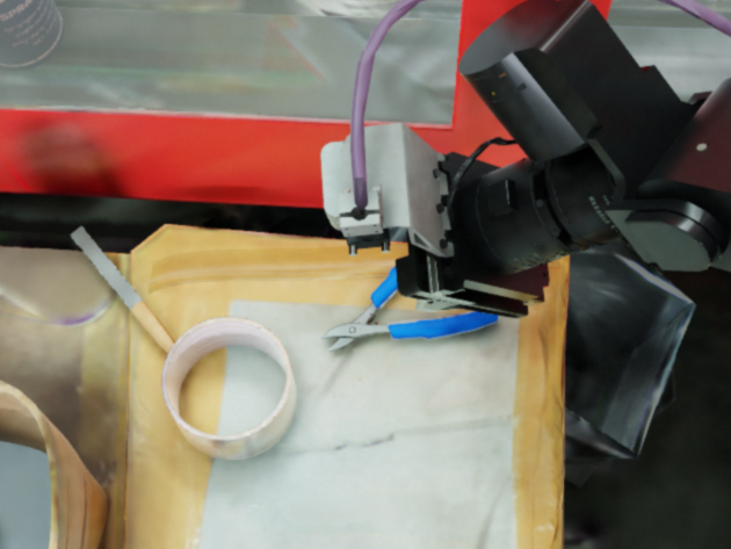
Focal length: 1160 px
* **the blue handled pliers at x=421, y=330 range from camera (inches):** 32
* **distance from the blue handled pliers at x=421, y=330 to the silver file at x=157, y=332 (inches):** 7
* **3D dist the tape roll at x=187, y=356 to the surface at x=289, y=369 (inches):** 3
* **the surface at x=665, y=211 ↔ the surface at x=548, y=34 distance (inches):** 4
